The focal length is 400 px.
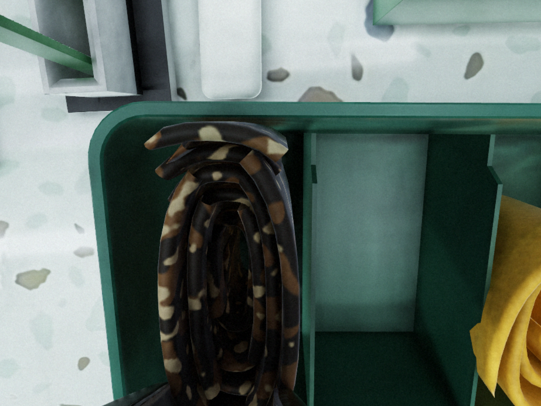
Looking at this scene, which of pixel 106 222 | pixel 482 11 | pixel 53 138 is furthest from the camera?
pixel 53 138

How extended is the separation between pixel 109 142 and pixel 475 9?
142mm

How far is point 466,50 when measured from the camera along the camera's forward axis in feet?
0.591

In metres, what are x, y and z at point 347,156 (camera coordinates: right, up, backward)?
(0.037, 0.022, -0.189)

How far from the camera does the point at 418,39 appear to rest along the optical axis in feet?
0.588

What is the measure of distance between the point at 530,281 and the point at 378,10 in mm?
121

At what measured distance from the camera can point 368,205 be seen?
0.195 meters

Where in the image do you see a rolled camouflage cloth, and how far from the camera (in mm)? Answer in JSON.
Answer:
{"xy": [244, 324], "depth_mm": 128}

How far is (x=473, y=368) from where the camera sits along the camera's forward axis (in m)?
0.142

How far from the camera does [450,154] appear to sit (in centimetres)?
16.2

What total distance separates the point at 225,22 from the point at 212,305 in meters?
0.113

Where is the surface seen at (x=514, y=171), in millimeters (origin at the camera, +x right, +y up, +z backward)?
(118, 15, -190)

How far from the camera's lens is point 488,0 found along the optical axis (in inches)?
5.46

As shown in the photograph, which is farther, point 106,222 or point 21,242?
point 21,242

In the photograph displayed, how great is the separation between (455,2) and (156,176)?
124 mm

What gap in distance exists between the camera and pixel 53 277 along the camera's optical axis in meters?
0.208

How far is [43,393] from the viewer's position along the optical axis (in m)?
0.224

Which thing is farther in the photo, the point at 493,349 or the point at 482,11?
the point at 482,11
